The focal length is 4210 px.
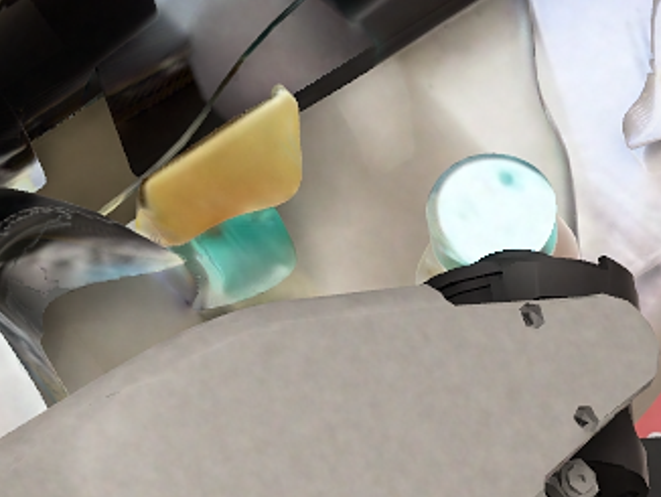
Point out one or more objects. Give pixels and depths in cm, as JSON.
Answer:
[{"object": "crumpled white sheet", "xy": [574, 49], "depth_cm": 151.2}, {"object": "yellow sponge", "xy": [266, 145], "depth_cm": 146.1}]

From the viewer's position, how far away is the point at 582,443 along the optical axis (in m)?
1.076

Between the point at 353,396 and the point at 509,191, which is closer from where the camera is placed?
the point at 353,396

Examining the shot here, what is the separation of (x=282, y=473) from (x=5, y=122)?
501mm

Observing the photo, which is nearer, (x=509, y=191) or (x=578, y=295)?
(x=578, y=295)

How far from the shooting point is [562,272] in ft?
3.643

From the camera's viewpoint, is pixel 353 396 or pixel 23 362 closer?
pixel 353 396

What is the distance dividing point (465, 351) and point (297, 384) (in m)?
0.052

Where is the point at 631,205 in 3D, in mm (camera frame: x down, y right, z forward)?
(-15, 106, 1481)

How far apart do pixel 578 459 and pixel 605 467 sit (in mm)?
13

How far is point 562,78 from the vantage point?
1507 millimetres

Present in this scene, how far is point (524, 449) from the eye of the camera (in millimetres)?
1065

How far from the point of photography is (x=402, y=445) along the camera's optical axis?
104.7cm

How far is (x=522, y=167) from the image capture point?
1398 millimetres

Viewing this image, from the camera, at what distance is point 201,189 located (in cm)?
145.8

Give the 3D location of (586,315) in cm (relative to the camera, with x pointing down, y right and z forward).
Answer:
(1.7, 6.6, 109.2)

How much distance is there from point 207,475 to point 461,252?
1.236 feet

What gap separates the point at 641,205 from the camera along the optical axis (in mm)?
1481
